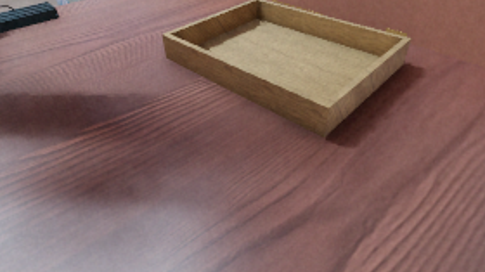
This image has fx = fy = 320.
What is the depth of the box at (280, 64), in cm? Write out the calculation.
Real size ≈ 29.7 cm
Opposite edges: (163, 34), (375, 89)
Size in the image = √((375 - 163)² + (89 - 34)²) = 219 px
Distance from the camera = focal length · real size / size in the image = 320 · 29.7 / 219 = 43.4 cm
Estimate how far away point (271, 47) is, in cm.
50.3
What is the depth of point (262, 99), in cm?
37.8
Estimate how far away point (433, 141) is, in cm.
32.9
